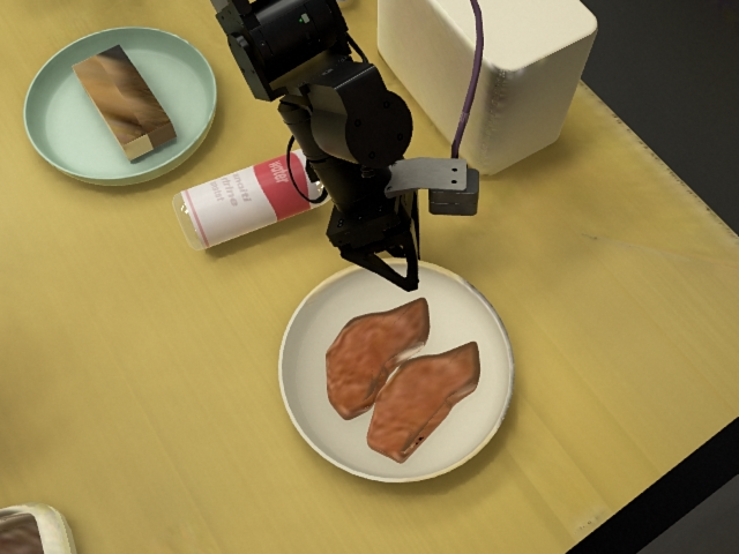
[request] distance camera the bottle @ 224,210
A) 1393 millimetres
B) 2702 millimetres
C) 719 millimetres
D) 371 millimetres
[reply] C)
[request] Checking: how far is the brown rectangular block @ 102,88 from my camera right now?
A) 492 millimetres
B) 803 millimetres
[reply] B)
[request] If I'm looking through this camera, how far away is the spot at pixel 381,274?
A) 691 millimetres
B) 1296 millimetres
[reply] A)
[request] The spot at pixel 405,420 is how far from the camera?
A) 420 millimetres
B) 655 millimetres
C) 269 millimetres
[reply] B)
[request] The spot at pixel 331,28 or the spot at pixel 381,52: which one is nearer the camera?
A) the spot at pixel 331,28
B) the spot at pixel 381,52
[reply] A)
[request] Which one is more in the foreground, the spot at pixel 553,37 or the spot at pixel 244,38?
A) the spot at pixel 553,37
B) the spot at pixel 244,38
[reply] B)
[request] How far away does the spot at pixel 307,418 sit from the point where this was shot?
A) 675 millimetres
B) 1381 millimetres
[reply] A)
